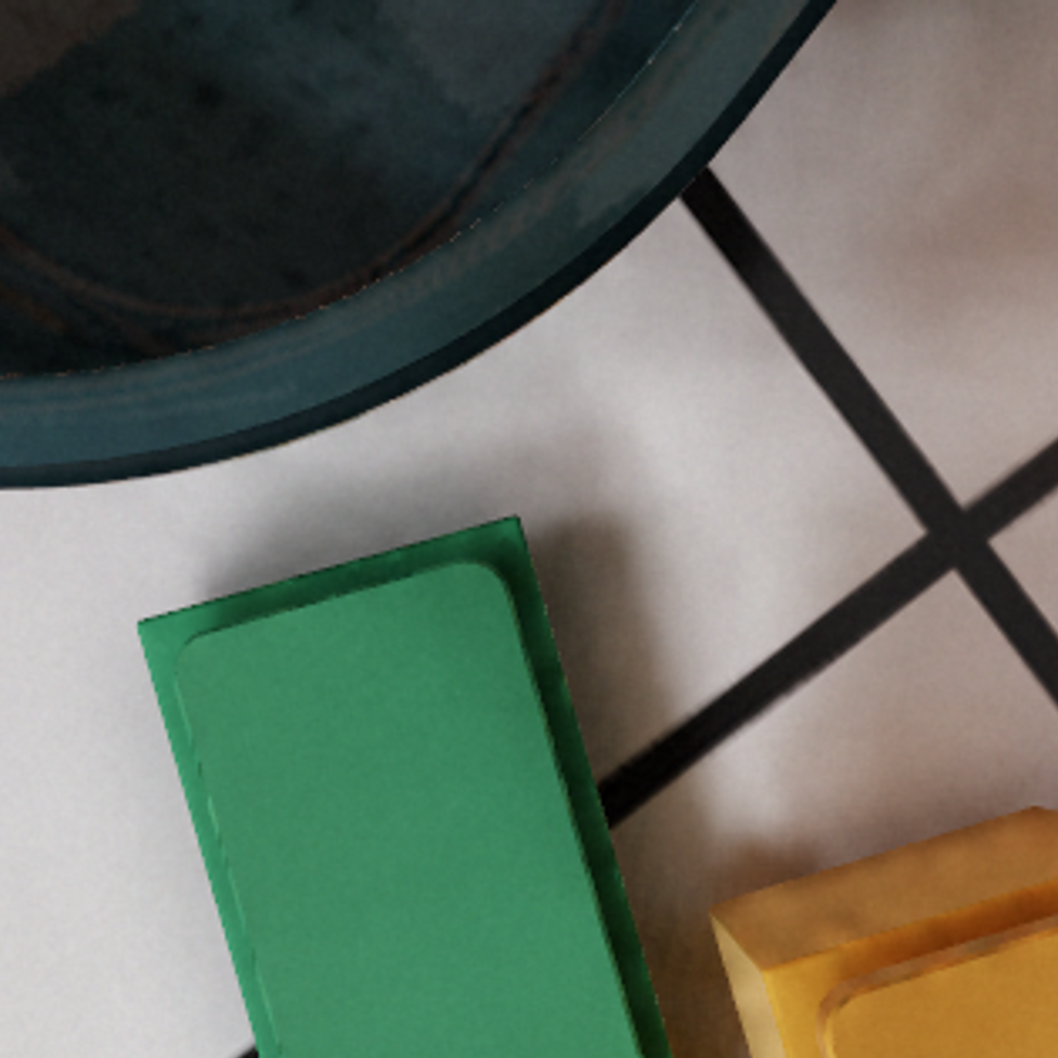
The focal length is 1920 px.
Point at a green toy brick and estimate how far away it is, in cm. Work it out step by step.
Position in the image: (424, 717)
Opposite edges: (245, 1005), (627, 896)
Apparent size = sqrt((627 - 245)^2 + (1005 - 896)^2) = 397 px
Real size ≈ 3.1 cm
Distance = focal length * real size / apparent size = 1920 * 3.1 / 397 = 15.0 cm
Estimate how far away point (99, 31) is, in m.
0.16
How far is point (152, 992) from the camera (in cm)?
17.1
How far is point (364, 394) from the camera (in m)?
0.10
